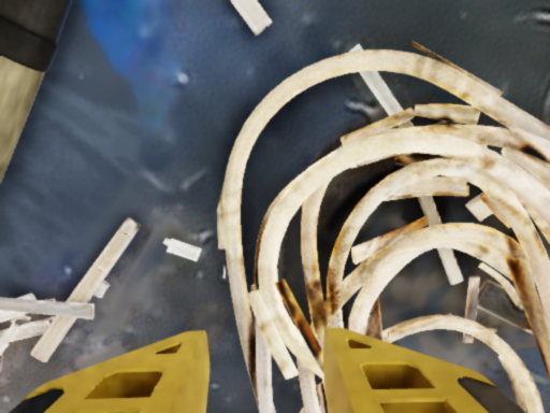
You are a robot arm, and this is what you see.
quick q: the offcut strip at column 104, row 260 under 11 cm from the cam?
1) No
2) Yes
1)

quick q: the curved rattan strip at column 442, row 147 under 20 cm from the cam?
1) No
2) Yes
2)

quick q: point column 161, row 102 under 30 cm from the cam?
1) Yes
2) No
1)

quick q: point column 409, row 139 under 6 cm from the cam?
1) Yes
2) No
2)

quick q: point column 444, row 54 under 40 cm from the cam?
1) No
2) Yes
2)

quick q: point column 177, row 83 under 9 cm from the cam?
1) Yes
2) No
2)

